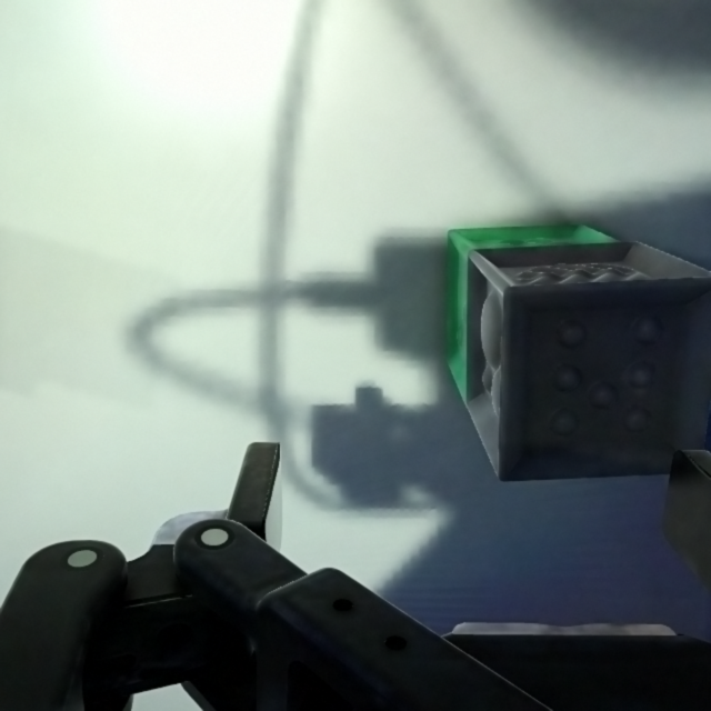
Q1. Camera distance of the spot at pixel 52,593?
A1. 9.5 cm

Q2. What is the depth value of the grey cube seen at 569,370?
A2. 18.6 cm

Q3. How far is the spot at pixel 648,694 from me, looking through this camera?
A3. 8.4 cm

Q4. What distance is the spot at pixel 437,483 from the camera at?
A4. 31.2 cm

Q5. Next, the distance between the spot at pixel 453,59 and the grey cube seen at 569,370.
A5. 13.5 cm

